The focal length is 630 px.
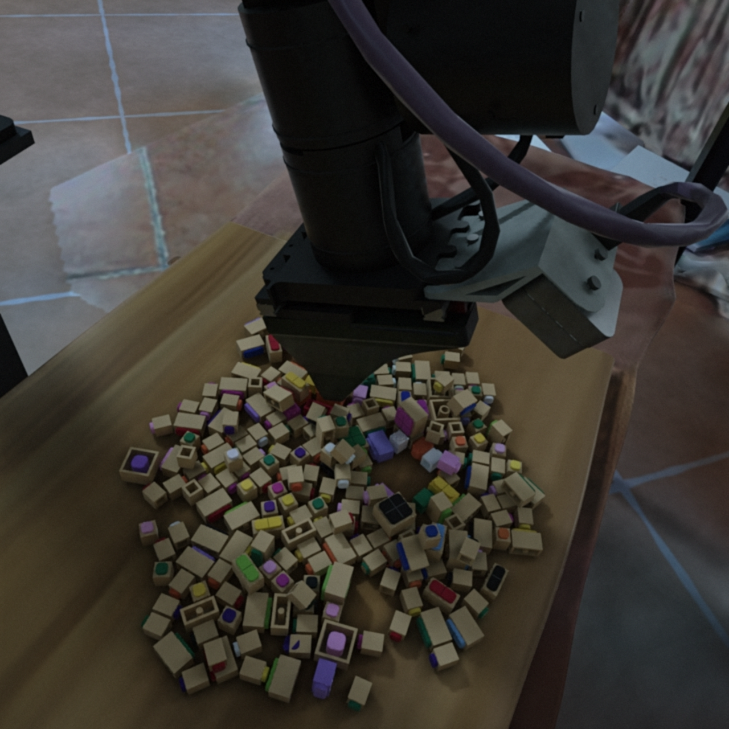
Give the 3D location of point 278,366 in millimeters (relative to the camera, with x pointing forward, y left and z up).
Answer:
(408, 56, -1)

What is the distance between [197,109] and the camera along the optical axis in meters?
1.550

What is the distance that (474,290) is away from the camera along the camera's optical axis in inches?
9.64

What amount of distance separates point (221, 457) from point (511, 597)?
170 millimetres

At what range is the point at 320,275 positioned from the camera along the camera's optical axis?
277mm

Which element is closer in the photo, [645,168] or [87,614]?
[87,614]

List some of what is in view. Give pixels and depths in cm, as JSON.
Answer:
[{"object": "beige brick", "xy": [282, 607], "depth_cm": 29.2}]

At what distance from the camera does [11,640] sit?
0.282 meters

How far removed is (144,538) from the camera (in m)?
0.312

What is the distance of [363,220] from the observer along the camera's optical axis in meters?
0.254

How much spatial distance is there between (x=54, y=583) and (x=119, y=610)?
0.116ft

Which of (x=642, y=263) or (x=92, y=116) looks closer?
(x=642, y=263)

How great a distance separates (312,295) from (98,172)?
123.9cm

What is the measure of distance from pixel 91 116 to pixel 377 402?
1.400 meters

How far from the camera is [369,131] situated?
23.2 cm

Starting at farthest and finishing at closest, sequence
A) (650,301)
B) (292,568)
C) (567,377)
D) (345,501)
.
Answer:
(650,301) > (567,377) > (345,501) > (292,568)

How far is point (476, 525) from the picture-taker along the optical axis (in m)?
0.335

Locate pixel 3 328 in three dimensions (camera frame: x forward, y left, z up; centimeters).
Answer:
(61.9, 35.5, 3.6)
